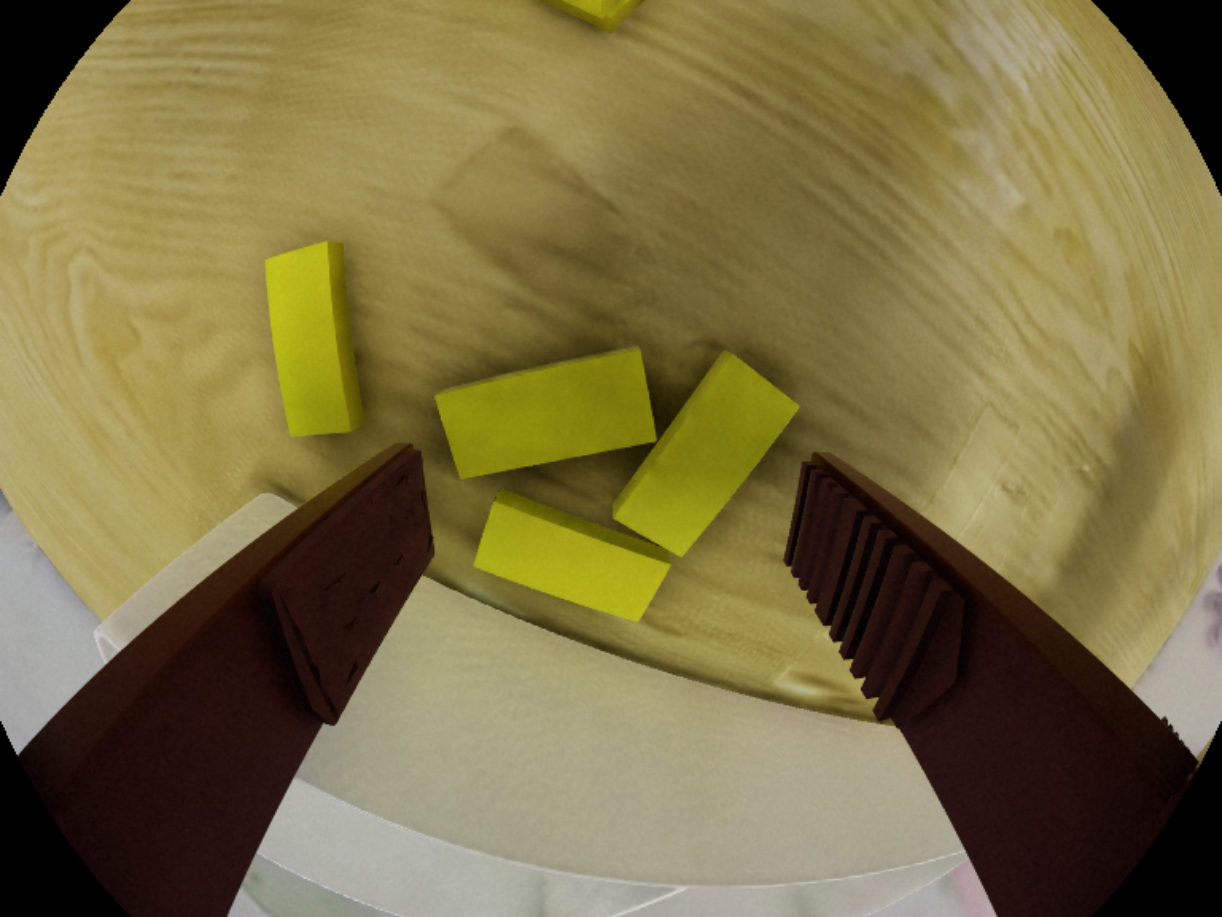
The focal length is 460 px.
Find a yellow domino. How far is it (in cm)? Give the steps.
Pixel: (594, 551)
Edges: (485, 527), (657, 589)
Size in the image = √((657 − 485)² + (589 − 527)²) = 183 px
True size ≈ 4.5 cm
Depth = focal length × true size / size in the image = 460 × 4.5 / 183 = 11.3 cm
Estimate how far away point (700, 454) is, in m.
0.099
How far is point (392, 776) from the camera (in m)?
0.063
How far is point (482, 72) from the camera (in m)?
0.074
